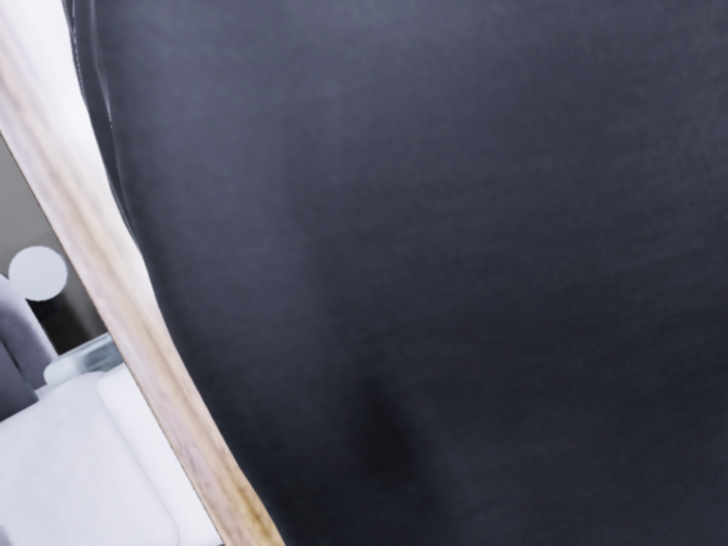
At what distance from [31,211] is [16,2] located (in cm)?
89.1

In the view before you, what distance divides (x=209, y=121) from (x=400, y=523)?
123mm

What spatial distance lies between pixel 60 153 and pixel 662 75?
193 mm

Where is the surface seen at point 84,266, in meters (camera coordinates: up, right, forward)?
(0.002, -0.097, 0.261)

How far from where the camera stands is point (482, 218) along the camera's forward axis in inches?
7.91

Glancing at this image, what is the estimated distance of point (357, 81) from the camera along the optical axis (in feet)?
0.622

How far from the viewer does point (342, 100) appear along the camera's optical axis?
0.190 m

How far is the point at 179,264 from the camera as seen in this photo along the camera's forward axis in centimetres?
19.1

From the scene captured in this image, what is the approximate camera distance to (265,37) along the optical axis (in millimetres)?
184

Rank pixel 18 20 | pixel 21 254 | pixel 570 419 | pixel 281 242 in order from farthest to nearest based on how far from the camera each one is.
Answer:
1. pixel 21 254
2. pixel 18 20
3. pixel 570 419
4. pixel 281 242

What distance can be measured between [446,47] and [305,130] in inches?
1.64

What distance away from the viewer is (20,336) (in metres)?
0.835

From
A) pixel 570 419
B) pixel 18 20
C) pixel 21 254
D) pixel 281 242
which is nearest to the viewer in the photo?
pixel 281 242

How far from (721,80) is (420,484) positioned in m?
0.139

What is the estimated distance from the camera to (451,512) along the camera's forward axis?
216 millimetres

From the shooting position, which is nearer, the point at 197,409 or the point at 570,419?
the point at 570,419

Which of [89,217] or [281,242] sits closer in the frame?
[281,242]

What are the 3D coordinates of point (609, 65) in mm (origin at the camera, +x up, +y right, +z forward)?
(55, 65, 199)

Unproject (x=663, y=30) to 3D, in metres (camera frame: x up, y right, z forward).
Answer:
(0.064, 0.079, 0.199)

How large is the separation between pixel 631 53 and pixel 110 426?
0.613 meters

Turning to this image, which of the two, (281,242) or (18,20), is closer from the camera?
(281,242)

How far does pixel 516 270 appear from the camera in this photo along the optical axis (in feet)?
0.673

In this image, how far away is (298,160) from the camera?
191 mm
